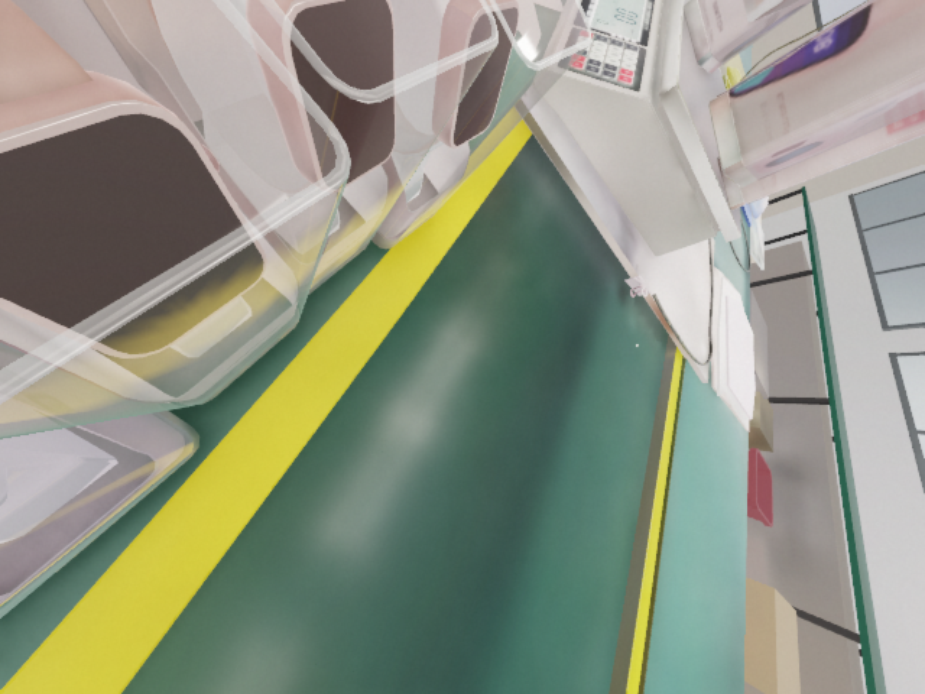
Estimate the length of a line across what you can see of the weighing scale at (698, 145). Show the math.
True size: about 27.0 cm
Edges: (667, 18), (740, 236)
Apparent size = sqrt((740 - 667)^2 + (236 - 18)^2) = 230 px
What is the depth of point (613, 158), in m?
0.33
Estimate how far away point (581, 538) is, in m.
0.30
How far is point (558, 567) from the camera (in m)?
0.27
